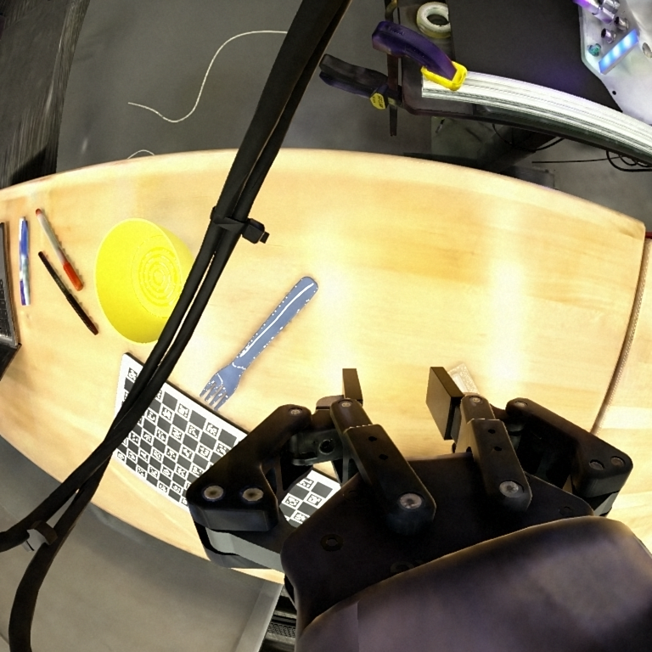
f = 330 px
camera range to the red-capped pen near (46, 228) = 32.6 cm
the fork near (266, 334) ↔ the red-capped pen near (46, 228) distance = 35.6 cm
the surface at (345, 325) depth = 29.2 cm
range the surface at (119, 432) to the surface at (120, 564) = 74.1 cm
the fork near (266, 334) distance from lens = 30.1 cm
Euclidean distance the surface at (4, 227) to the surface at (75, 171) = 21.6 cm
